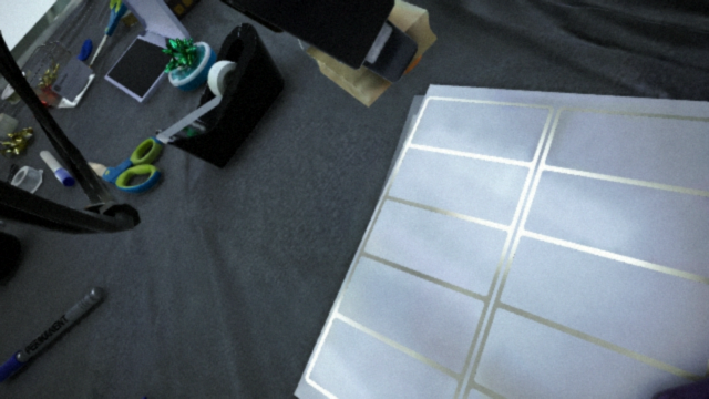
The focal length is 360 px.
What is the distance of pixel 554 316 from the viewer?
0.213 m

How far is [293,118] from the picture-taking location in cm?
40.0

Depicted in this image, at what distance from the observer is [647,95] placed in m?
0.246

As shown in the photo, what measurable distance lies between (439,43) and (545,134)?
0.148m

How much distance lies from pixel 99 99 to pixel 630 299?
0.811 m

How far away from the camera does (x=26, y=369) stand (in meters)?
0.423

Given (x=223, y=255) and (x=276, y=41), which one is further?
(x=276, y=41)

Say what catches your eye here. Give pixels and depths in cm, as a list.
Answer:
- green gift bow (180, 49): 49.8 cm
- black tape dispenser (213, 136): 38.6 cm
- pen (78, 310): 40.6 cm

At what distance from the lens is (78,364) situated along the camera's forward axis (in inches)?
15.23

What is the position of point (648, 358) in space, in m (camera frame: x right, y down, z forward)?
(0.153, 0.083, 0.188)

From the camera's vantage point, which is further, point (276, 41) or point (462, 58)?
point (276, 41)

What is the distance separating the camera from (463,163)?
0.920ft

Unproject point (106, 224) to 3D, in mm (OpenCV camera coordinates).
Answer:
(-61, 6, 88)

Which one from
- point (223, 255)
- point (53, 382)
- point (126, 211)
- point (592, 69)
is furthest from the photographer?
point (53, 382)

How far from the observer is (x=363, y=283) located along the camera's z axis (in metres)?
0.275

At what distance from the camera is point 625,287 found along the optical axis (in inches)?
8.04

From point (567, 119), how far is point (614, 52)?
0.206 feet

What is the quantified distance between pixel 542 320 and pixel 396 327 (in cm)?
9.2
